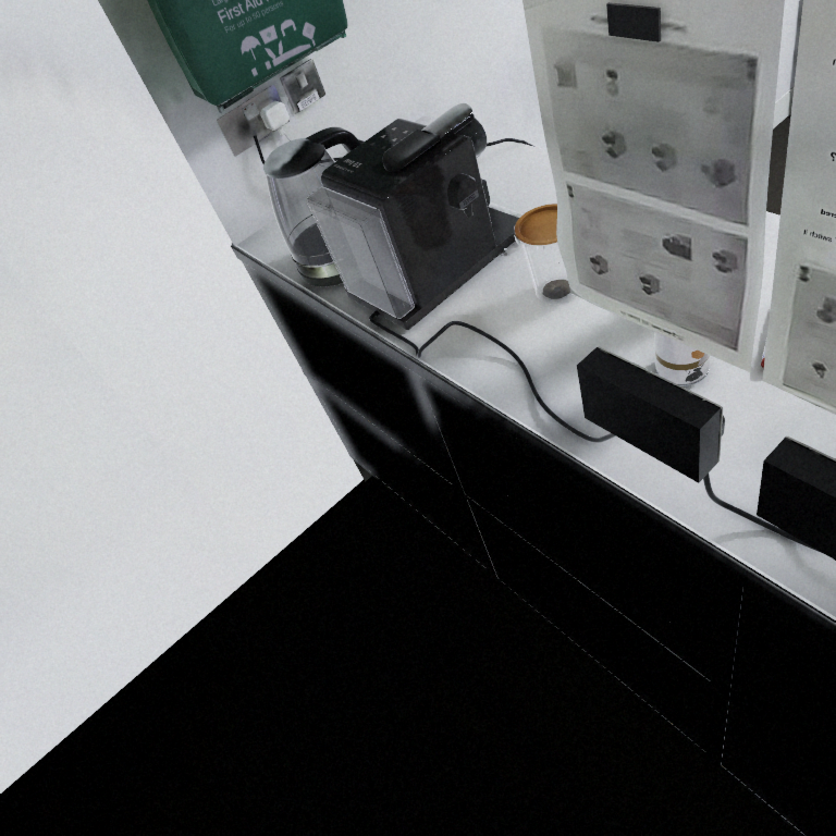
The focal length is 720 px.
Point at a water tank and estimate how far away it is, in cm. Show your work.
Position in the image: (342, 221)
Edges: (336, 191), (392, 315)
Apparent span = √((392 - 336)² + (315 - 191)²) = 136 px
Real span ≈ 21.9 cm
Depth = focal length × real span / apparent span = 720 × 21.9 / 136 = 115.9 cm
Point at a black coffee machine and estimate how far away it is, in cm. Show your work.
Position in the image: (429, 230)
Edges: (383, 128), (448, 296)
Apparent span = √((448 - 383)² + (296 - 128)²) = 180 px
Real span ≈ 30.1 cm
Depth = focal length × real span / apparent span = 720 × 30.1 / 180 = 120.4 cm
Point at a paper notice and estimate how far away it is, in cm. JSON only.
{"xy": [666, 113], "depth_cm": 49.0}
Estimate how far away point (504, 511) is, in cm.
134.6
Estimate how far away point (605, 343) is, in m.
1.085
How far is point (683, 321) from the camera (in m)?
0.618
